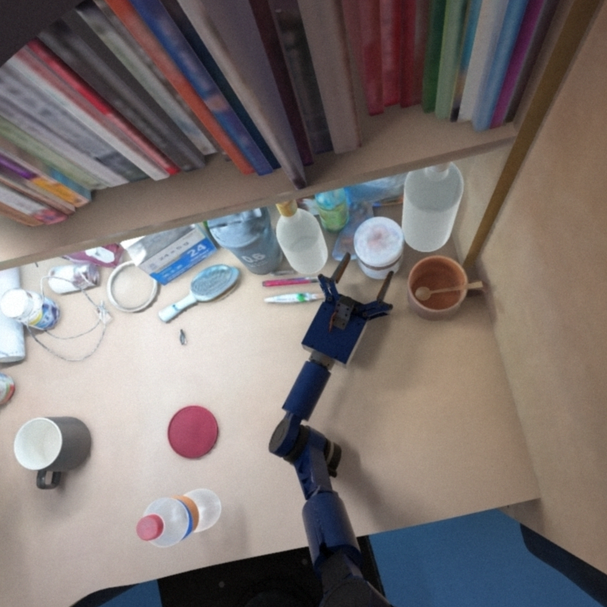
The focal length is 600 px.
Going by depth from the camera, is the single book located at (x=166, y=31) the nearer one relative to the point at (x=444, y=109)? Answer yes or no.
yes
Which is the more distant of the point at (x=77, y=13) and the point at (x=440, y=171)?
point at (x=440, y=171)
How much greater is the camera distance to the point at (x=162, y=122) than to the point at (x=238, y=12)? Measure in cm. Number only.
7.8
how far away is the point at (x=59, y=65) from the camera in this shot
Measure in cm. Number only.
45.6
Is distance camera to the point at (x=44, y=438) smaller than 200 centimeters? Answer yes or no.
yes
Please determine how far apart the single book located at (x=166, y=31) and the point at (x=162, y=122) are. Measure in cm. Number only.
15.2
Straight-line distance, the point at (x=77, y=13) to the point at (x=444, y=109)? Measure in cm. Number only.
35.0
How distant is the point at (x=59, y=65) from the point at (x=440, y=171)? Measure in cm. Number only.
51.8
